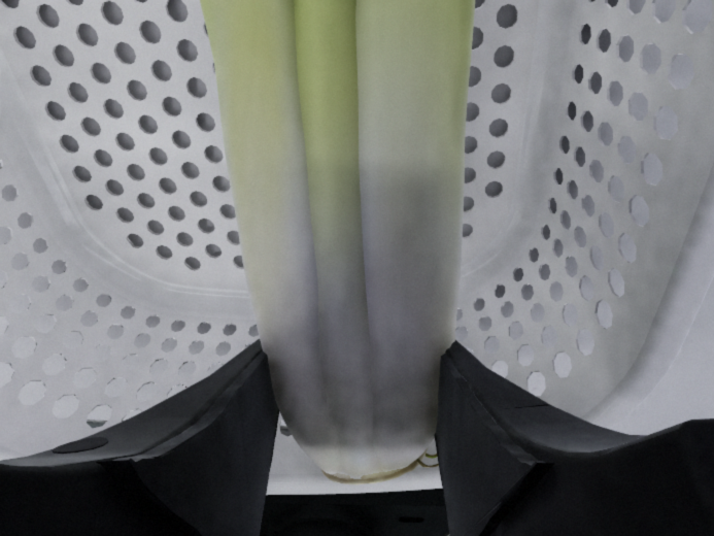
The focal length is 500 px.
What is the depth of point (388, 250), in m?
0.105
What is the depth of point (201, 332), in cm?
24.8
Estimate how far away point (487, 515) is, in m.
0.083
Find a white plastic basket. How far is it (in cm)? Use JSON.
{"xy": [676, 243], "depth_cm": 12.2}
